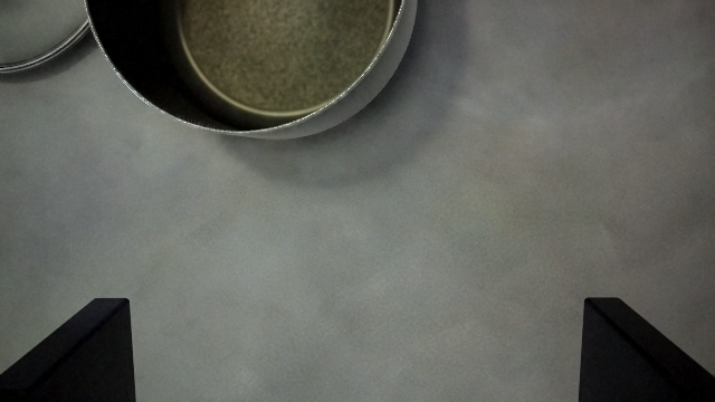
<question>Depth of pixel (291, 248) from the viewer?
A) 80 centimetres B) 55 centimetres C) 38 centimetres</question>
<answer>C)</answer>
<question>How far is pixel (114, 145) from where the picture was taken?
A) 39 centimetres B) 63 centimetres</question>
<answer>A)</answer>
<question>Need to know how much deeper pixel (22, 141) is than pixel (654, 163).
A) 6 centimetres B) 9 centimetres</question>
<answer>A)</answer>
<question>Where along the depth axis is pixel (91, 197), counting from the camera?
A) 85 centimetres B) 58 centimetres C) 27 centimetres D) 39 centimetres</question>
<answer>D)</answer>
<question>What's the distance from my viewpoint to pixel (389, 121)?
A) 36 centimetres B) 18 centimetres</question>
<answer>A)</answer>
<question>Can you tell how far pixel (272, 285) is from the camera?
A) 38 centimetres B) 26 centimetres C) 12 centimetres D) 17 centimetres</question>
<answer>A)</answer>
